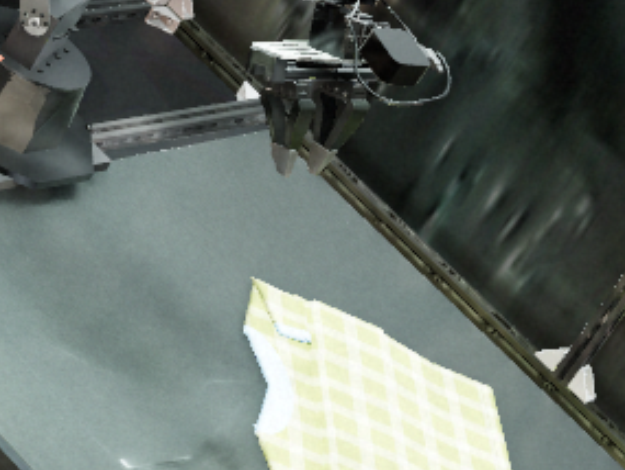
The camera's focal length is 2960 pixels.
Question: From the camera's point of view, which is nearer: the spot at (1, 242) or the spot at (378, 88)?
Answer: spot at (1, 242)

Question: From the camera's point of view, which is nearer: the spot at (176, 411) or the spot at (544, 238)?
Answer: spot at (176, 411)

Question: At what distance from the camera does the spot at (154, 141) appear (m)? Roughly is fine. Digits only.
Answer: 3.0

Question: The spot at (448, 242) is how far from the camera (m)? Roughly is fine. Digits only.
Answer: 3.0

